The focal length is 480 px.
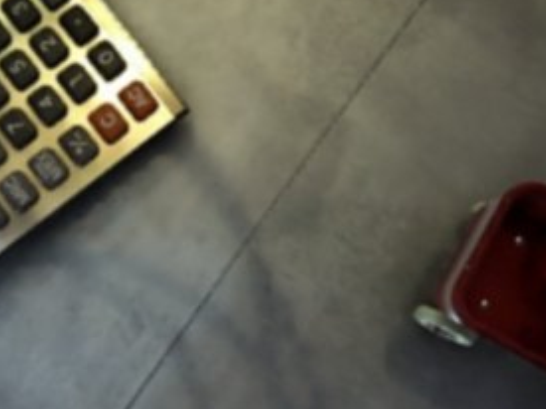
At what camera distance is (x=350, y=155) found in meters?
0.206

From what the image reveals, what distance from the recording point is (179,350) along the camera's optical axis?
179mm

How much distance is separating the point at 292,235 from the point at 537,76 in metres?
0.115

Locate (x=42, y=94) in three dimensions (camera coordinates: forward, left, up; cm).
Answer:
(16.4, 8.5, 4.0)

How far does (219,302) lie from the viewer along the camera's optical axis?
0.185m

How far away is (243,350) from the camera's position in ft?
0.607

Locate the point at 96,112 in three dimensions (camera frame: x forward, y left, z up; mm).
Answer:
(168, 66, 33)

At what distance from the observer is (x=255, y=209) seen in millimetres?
193

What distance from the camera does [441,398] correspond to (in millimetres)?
202

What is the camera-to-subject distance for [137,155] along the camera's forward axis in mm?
184

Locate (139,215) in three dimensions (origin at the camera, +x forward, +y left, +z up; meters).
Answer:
(0.181, 0.054, -0.005)

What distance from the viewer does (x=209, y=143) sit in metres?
0.192

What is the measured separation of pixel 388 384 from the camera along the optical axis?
0.649ft
